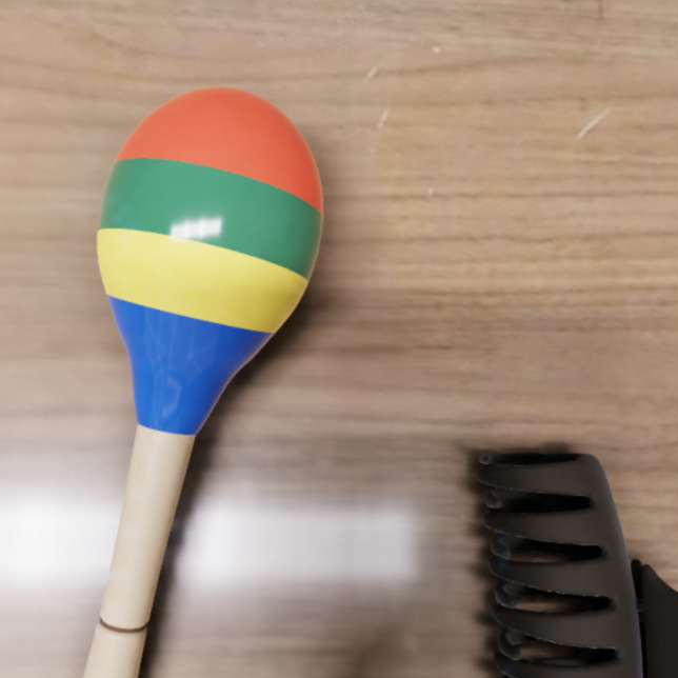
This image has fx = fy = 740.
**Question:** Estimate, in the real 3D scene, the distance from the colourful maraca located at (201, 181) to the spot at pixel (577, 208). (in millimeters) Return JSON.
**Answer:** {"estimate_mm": 128}

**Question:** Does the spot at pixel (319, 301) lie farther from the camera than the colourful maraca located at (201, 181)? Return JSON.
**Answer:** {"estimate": true}

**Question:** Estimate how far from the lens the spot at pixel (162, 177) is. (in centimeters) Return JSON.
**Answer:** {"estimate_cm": 16.8}

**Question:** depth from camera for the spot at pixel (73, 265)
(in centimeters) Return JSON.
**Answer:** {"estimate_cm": 21.9}

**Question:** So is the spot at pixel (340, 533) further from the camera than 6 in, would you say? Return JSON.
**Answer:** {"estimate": true}

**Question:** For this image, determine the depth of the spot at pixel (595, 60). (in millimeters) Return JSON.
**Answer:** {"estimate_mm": 243}

